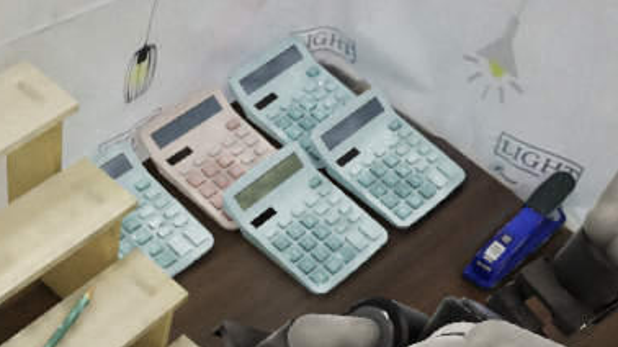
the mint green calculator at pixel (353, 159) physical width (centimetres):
15
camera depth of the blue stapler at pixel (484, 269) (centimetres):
105
